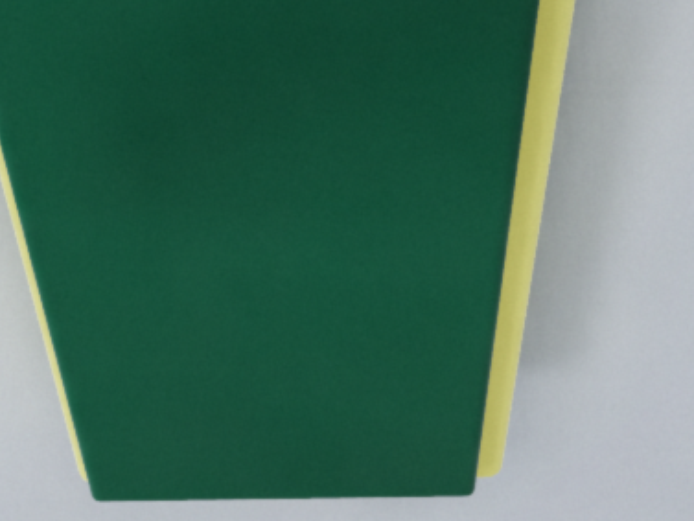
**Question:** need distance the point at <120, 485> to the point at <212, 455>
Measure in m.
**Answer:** around 0.016 m

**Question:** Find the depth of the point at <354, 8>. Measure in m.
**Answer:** around 0.118 m

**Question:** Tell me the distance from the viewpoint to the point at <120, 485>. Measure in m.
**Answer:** around 0.174 m

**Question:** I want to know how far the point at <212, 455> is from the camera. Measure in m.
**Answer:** around 0.169 m

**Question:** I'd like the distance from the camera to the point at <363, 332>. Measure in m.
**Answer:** around 0.152 m

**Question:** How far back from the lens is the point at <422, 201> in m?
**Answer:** around 0.137 m

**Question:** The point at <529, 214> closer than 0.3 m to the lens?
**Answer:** yes

